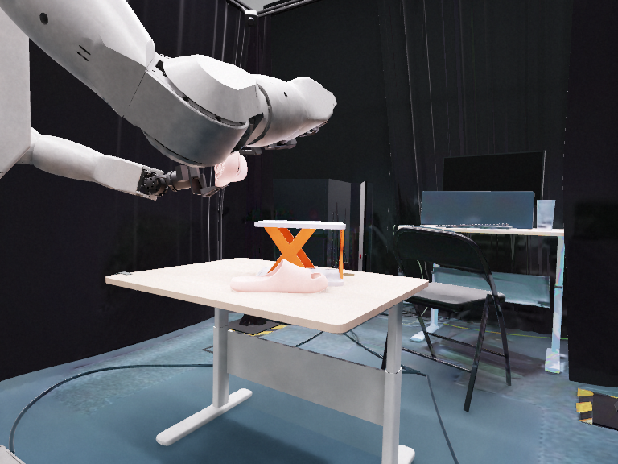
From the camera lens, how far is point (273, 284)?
0.992m

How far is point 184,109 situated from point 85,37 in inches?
4.59

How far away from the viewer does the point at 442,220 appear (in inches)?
91.98

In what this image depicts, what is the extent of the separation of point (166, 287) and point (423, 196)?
177.7 cm

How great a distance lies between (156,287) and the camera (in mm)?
1029

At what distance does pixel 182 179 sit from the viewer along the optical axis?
1.082 metres

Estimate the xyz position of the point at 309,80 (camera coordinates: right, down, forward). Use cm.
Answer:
(0.1, -28.1, 72.5)

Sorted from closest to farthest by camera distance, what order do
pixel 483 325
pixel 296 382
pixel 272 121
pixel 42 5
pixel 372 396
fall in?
pixel 42 5 → pixel 272 121 → pixel 372 396 → pixel 296 382 → pixel 483 325

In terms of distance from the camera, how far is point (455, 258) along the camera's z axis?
1675 millimetres

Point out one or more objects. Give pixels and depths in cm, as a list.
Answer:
- container [547,213]: 194.9 cm
- folding chair [418,239]: 176.7 cm
- shoe rack [277,234]: 108.6 cm

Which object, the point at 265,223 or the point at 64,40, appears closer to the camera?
the point at 64,40

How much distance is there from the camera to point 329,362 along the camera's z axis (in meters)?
1.282

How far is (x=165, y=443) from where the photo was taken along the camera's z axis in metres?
1.300

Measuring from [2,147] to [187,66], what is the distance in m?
0.443

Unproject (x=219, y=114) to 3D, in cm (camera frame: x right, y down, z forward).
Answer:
(-9.5, -12.4, 41.4)

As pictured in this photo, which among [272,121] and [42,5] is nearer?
[42,5]

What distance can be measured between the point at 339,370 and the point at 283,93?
37.64 inches

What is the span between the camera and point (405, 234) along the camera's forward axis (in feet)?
5.915
